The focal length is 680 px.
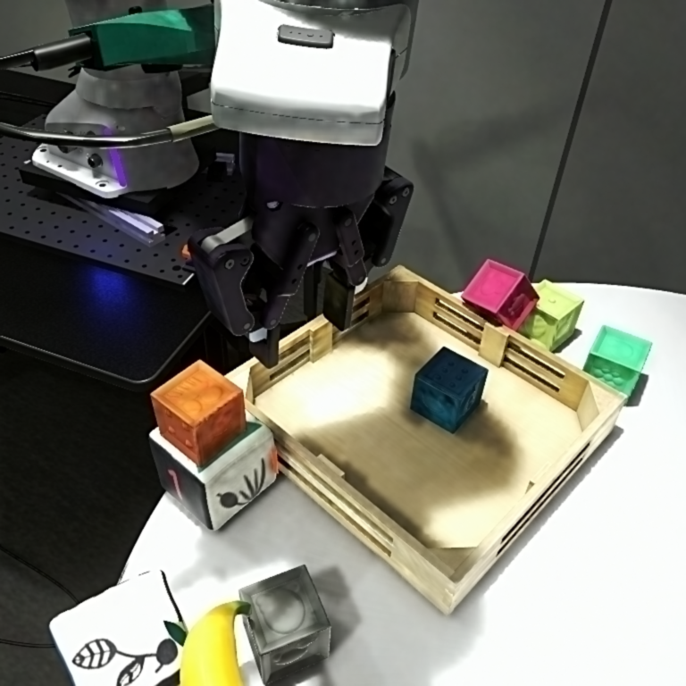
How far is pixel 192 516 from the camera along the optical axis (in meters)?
0.624

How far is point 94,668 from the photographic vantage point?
1.468 ft

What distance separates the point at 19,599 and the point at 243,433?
39.28 inches

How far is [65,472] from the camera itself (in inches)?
60.39

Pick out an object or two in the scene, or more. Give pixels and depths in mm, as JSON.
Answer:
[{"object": "orange block", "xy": [181, 410], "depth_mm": 546}, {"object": "yellow banana", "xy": [213, 631], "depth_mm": 438}, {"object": "grey block", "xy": [276, 643], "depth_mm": 488}, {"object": "blue cube", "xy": [454, 394], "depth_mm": 665}, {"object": "black white block", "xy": [198, 492], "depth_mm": 572}, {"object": "pink cube", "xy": [490, 288], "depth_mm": 750}]

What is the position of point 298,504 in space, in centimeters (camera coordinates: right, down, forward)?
(-4.1, 15.1, 63.7)

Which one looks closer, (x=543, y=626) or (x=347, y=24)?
(x=347, y=24)

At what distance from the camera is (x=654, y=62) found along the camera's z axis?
1.308 metres

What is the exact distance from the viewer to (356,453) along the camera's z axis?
67.5 centimetres

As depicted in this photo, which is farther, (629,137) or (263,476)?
(629,137)

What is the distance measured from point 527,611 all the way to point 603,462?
0.619 feet

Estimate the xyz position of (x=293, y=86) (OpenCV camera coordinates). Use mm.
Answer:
(-18, -91, 242)

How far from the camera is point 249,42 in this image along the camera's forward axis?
0.251 m

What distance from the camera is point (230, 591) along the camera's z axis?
57.2 centimetres

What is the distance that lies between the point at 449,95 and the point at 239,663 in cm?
135.5

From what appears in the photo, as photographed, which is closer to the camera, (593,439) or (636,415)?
(593,439)

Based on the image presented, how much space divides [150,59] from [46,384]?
1.566 metres

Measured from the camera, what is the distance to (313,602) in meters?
0.512
